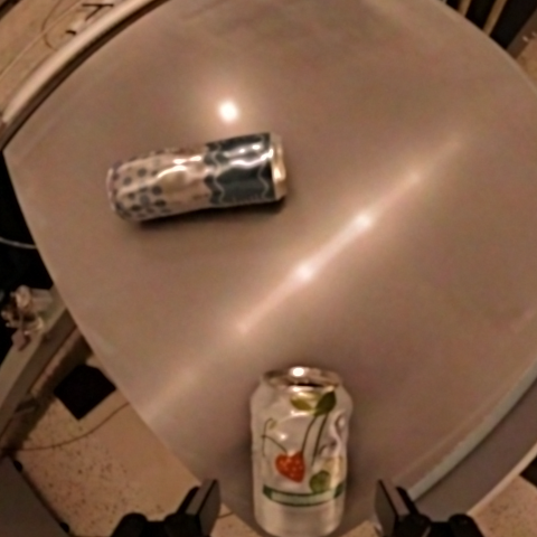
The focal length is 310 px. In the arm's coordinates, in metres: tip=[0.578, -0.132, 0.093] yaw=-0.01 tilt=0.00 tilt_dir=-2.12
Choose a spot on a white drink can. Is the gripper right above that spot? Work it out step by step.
White drink can: at (304, 487)
Spot straight below the gripper: (297, 475)
Error right in the picture ≈ 0.004 m
Error up in the picture ≈ -0.009 m
Picture right, in the arm's axes = (cos(yaw), sin(yaw)) = (cos(-0.01), sin(-0.01)) = (1.000, -0.010)
Picture up, in the arm's axes = (-sin(yaw), cos(yaw)) = (0.010, 1.000)
Move = error right × picture right + error up × picture up = 0.004 × (1.000, -0.010) + (-0.009) × (0.010, 1.000) = (0.004, -0.009) m
New position = tip + move = (0.578, -0.132) + (0.004, -0.009) = (0.582, -0.141) m
Distance to move = √(0.004² + (-0.009)²) = 0.010 m
Lined up (within 0.02 m)? 0.010 < 0.02, so yes
